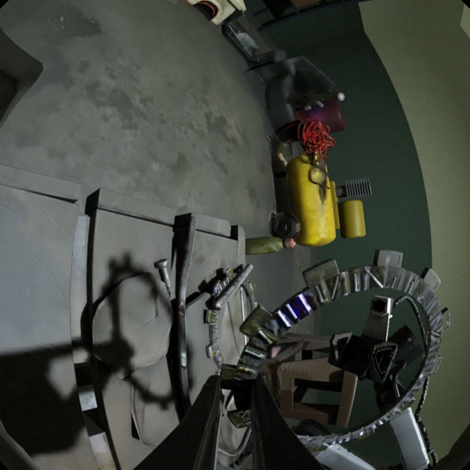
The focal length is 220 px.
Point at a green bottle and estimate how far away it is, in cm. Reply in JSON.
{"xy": [276, 245], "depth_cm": 69.4}
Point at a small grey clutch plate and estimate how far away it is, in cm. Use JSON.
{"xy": [300, 304], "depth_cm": 7.6}
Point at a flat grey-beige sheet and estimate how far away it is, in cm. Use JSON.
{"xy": [129, 329], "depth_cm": 12.6}
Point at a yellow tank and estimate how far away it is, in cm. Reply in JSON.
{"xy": [347, 215], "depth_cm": 104.0}
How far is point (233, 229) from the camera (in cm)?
26.8
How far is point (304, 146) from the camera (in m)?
1.213
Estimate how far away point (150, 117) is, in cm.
54.6
